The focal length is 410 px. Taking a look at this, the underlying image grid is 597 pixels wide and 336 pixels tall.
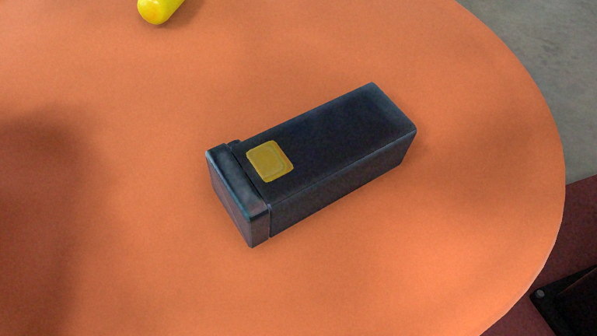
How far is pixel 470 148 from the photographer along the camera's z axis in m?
0.172

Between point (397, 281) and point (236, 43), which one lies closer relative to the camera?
point (397, 281)

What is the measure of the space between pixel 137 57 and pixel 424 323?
16.7 cm

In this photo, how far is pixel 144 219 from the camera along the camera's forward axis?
0.471 feet

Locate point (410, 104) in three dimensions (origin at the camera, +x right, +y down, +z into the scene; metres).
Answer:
(0.051, -0.029, 0.184)

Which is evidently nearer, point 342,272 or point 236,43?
point 342,272

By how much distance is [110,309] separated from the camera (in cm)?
12.9

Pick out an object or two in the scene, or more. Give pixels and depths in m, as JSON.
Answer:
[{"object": "small dark grey box", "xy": [296, 154], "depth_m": 0.133}]

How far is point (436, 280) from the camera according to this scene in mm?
142

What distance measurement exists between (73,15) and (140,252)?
0.147 meters

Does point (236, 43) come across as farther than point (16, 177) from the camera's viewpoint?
Yes

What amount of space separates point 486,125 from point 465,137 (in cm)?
1.5

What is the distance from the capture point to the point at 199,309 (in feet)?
0.425

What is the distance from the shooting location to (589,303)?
20.23 inches

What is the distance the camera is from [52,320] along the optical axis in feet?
0.422

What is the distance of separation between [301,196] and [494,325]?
1.805 ft

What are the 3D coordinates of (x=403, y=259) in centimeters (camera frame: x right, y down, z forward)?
(3.7, 3.2, 14.2)

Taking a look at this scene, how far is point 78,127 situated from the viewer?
0.543 feet
